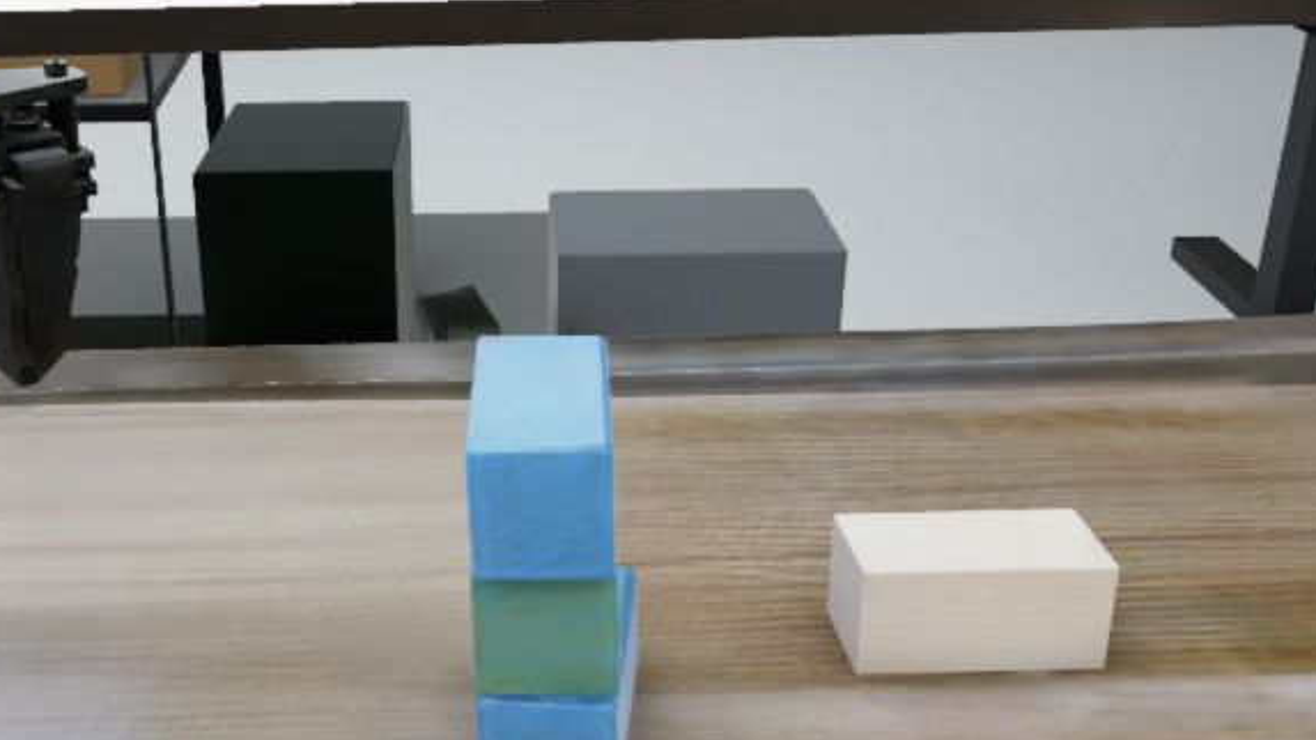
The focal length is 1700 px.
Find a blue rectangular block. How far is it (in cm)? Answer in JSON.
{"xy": [559, 384], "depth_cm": 35.6}
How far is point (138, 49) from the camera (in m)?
0.504
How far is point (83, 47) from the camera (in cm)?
50.3
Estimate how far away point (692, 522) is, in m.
0.487
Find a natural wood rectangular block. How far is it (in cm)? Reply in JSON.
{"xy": [986, 596], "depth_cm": 40.7}
